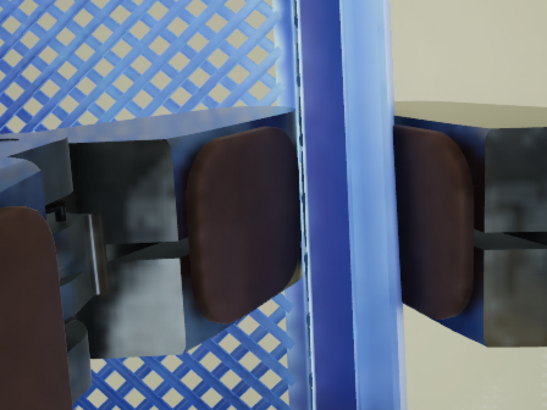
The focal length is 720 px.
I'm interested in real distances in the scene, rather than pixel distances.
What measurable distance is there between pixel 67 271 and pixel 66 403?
0.084ft

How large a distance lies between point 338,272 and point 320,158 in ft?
0.068

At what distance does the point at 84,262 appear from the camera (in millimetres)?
104

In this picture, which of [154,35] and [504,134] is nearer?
[504,134]

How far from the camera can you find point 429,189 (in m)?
0.110

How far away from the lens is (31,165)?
7.9cm

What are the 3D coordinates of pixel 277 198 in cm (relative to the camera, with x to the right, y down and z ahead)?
(0.1, -0.1, 12.6)

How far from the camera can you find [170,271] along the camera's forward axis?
0.354 feet

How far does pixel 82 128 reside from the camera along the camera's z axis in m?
0.120

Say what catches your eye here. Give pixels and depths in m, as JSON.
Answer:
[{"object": "blue basket", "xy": [347, 109], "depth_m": 0.113}]

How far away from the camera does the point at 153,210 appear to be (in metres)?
0.106

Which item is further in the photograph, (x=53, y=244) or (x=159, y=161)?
(x=159, y=161)

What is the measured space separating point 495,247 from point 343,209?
1.23 inches

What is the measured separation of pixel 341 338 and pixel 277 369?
88 mm

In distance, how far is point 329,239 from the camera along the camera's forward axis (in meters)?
0.130

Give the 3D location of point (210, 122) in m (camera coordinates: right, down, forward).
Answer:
(-0.011, -0.014, 0.121)

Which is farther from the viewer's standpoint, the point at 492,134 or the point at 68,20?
the point at 68,20

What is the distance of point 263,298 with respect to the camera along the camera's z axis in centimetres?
12.4
